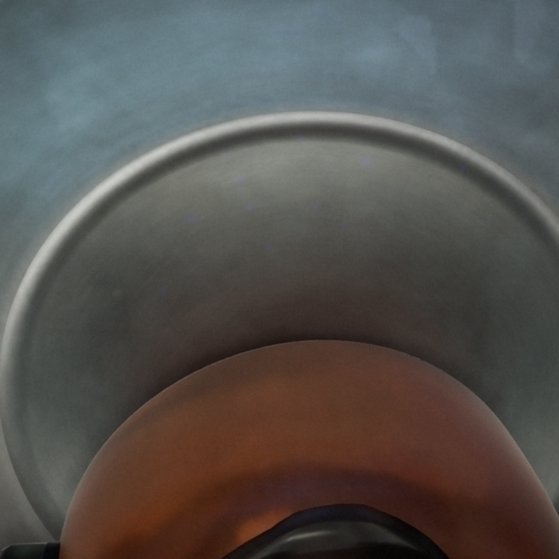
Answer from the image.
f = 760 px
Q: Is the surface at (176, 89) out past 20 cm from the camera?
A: No.
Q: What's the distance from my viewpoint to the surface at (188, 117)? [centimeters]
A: 9.3 cm.
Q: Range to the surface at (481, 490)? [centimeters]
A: 7.4 cm.
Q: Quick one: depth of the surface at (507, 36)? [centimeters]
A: 7.9 cm.
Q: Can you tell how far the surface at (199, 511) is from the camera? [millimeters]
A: 72 mm.
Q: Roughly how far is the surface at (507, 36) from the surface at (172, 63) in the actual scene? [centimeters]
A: 3.5 cm.
